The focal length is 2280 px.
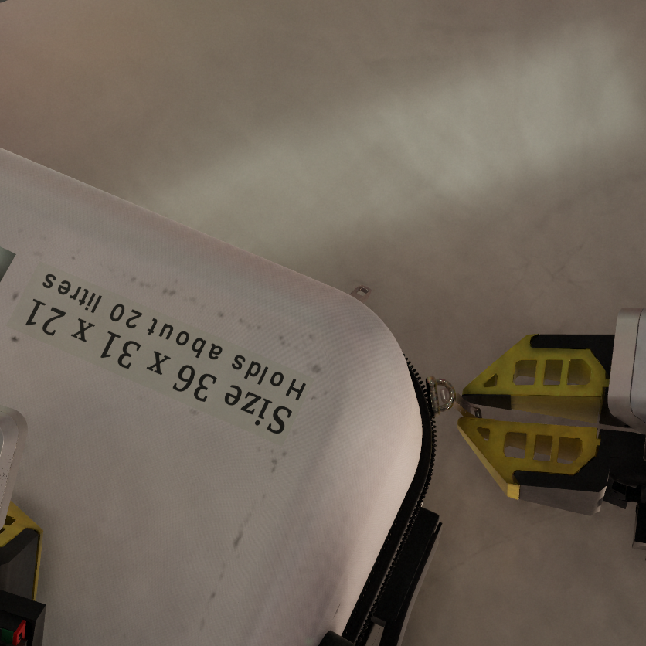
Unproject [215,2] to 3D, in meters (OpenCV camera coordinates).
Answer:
(-0.051, -0.153, 1.084)

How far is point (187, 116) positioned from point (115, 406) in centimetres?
28.5

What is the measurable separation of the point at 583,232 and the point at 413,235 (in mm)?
77

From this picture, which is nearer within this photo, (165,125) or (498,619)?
(498,619)

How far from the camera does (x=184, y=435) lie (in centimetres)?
80.9

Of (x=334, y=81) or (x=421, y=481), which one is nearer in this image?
(x=421, y=481)

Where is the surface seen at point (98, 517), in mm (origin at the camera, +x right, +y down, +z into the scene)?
(-79, 68, 802)

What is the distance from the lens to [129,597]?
31.25 inches

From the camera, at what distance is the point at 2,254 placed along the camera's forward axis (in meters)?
0.832

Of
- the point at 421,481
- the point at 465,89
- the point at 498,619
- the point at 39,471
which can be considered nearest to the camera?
the point at 39,471

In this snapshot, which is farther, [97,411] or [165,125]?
[165,125]

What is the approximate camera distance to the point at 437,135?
1.057 meters

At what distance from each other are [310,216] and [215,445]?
0.857 ft

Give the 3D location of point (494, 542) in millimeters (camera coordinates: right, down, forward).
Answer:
(75, 96, 1000)

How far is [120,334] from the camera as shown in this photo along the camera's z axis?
0.821 meters

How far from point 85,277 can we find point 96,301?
0.010 m

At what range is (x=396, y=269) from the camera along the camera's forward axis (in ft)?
3.410

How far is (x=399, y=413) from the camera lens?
0.823m

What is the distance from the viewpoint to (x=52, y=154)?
1067 millimetres

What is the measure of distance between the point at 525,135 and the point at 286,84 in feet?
0.377

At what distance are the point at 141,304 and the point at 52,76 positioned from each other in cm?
28.5

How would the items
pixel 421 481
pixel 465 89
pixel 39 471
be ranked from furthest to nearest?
pixel 465 89
pixel 421 481
pixel 39 471

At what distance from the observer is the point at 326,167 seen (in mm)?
1056
